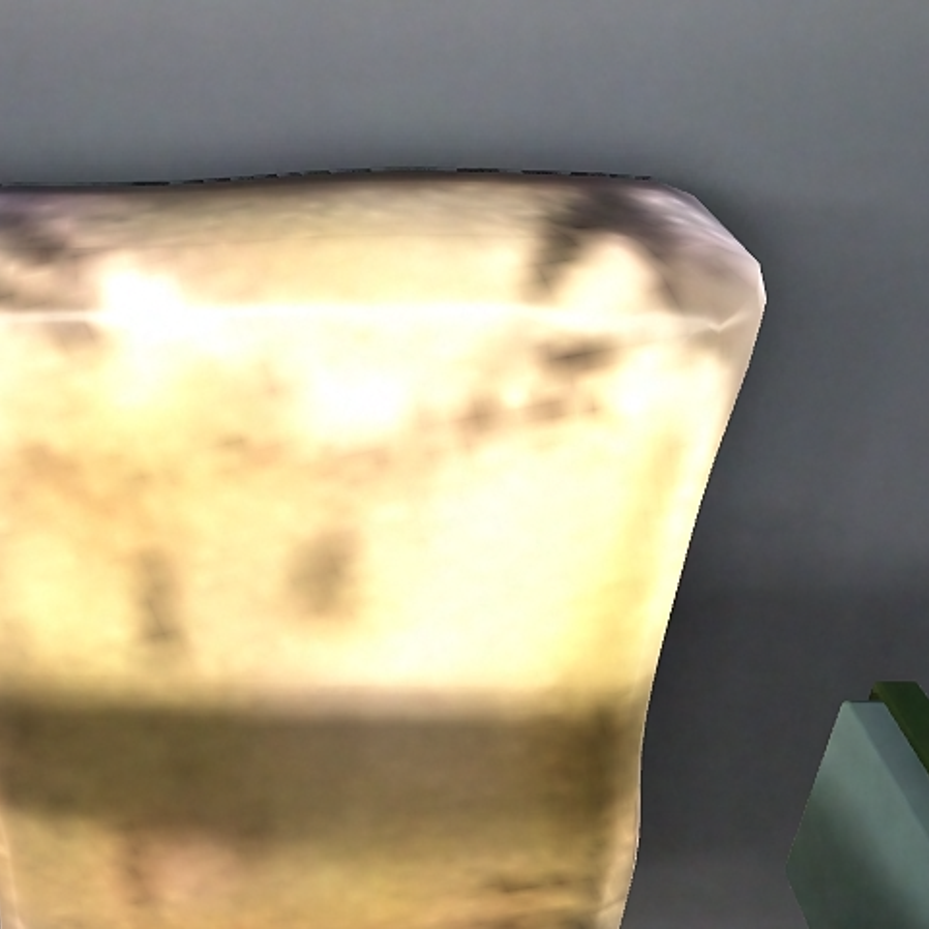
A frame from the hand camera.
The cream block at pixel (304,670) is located 1.2 centimetres from the end effector's fingertips.
